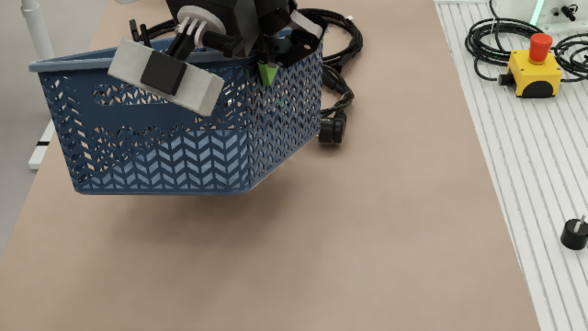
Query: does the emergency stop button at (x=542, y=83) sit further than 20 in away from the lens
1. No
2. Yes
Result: 2
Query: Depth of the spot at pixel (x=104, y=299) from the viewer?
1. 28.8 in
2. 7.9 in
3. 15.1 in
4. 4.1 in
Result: 1
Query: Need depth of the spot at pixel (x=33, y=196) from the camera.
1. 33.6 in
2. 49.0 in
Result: 1
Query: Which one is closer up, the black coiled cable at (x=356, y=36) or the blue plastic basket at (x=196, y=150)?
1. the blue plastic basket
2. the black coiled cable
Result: 1
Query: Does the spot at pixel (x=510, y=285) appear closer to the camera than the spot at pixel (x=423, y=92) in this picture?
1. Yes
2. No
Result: 1
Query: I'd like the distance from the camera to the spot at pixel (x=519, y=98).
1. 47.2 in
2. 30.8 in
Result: 1
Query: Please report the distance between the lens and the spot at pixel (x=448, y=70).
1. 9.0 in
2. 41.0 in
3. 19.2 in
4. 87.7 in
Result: 2
